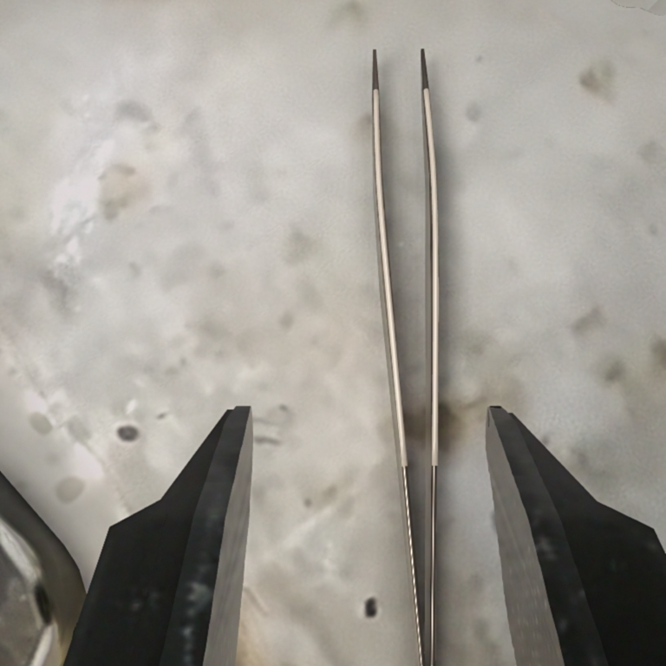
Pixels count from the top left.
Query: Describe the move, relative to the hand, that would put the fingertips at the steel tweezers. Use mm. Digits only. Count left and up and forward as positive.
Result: (-16, 21, 72)
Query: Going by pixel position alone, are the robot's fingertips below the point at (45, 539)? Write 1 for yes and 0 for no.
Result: 0
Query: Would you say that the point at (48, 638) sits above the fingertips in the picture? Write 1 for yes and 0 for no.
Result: 0
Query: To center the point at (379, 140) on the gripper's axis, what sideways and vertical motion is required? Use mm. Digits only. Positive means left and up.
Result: (-5, 24)
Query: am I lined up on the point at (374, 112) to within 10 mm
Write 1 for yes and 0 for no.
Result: 0
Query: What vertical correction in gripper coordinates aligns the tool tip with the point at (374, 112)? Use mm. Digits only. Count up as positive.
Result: 30
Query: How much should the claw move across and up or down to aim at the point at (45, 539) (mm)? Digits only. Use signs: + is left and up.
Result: (64, -41)
